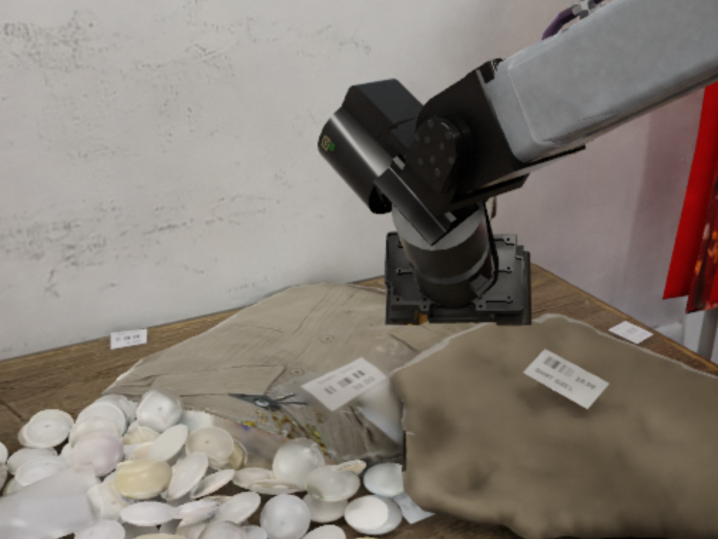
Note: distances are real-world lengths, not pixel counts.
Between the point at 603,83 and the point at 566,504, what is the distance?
350 millimetres

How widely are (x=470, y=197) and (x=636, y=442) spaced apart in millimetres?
320

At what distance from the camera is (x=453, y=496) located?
61.6cm

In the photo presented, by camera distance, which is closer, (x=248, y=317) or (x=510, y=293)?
(x=510, y=293)

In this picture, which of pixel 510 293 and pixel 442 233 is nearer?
pixel 442 233

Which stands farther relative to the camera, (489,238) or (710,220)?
(710,220)

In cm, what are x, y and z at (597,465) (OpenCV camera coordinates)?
(19.0, 15.6, 64.3)

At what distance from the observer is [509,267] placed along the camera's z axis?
0.587 metres

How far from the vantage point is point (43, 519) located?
1.893 ft

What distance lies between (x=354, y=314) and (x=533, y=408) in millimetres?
242

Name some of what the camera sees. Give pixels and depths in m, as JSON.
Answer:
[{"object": "long whitish strip", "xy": [12, 521], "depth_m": 0.567}]

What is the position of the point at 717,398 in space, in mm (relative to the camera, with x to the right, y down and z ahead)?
(325, 117, 734)

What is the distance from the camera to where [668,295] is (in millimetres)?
1129

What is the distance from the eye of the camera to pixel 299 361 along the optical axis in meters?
0.793

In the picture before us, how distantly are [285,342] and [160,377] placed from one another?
135 millimetres

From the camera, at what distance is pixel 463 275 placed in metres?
0.543

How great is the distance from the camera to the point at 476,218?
494 mm

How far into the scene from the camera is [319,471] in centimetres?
63.3
